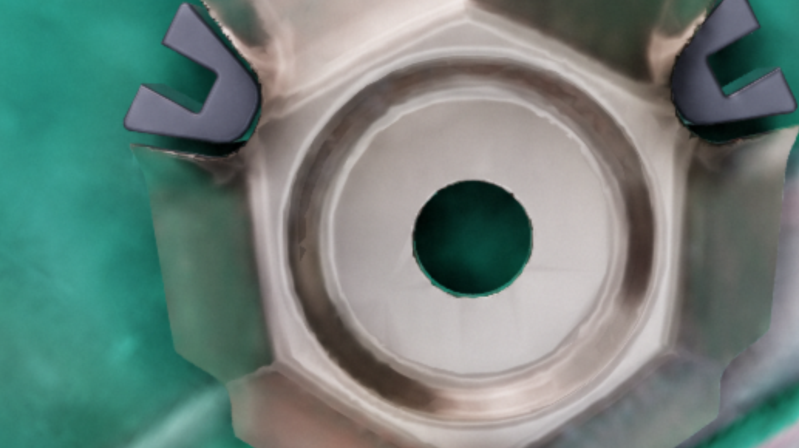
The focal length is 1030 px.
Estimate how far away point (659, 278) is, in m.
0.131
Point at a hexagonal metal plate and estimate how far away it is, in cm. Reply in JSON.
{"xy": [458, 88], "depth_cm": 12.8}
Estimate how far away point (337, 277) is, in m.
0.133
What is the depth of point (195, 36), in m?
0.129
